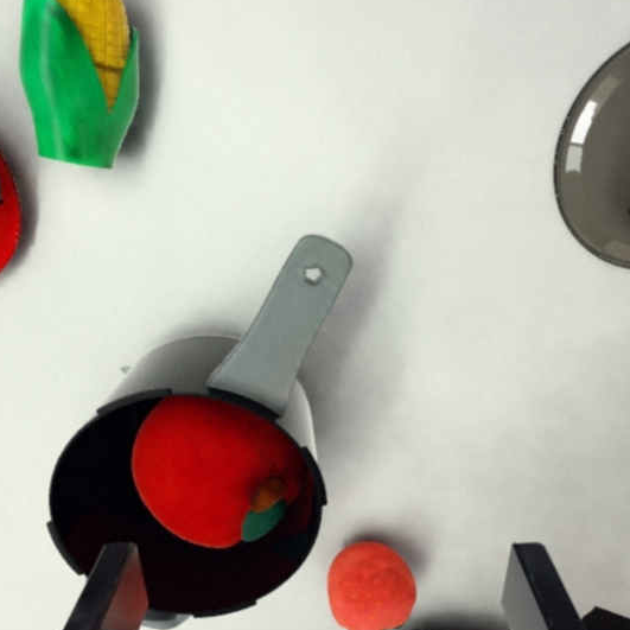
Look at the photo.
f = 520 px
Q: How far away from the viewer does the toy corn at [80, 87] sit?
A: Looks like 20.6 centimeters.
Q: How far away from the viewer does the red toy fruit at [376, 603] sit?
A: Looks like 29.4 centimeters.
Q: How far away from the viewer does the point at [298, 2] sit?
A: Looks like 22.9 centimeters.
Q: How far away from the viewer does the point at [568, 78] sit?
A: Looks like 23.7 centimeters.
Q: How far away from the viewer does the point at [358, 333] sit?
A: Looks like 28.4 centimeters.
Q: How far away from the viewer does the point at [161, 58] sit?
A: Looks like 23.8 centimeters.
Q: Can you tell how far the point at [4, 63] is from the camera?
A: 24.0 centimeters from the camera.
